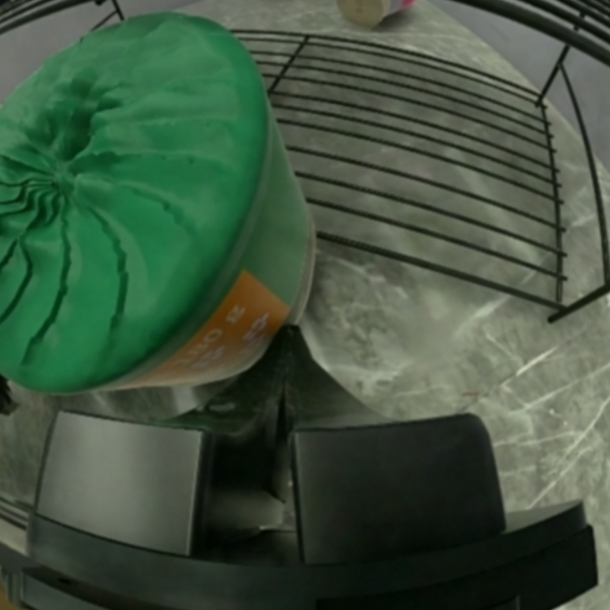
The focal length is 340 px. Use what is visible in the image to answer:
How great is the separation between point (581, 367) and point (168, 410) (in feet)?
0.76

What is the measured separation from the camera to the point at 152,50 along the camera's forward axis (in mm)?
66

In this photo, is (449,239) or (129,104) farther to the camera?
(449,239)

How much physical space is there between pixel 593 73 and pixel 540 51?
61 millimetres

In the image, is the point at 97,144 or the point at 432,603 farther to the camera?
the point at 97,144

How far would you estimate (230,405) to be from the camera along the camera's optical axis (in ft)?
0.23

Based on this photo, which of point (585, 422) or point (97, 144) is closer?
point (97, 144)

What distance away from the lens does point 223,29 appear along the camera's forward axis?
6.7 cm

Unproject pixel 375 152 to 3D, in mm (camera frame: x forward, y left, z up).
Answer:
(198, -45, 96)

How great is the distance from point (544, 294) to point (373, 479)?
0.19 metres

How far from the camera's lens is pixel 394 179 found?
0.629 feet

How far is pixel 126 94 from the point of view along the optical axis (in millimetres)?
65

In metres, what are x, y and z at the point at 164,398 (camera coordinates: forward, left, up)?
(0.161, 0.072, -0.049)

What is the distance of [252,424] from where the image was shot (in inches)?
2.20

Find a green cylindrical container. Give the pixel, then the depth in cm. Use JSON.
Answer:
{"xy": [132, 166], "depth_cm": 6.1}

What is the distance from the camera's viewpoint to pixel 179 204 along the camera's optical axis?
0.06m

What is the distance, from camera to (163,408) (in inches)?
6.29

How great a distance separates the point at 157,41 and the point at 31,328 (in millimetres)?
79
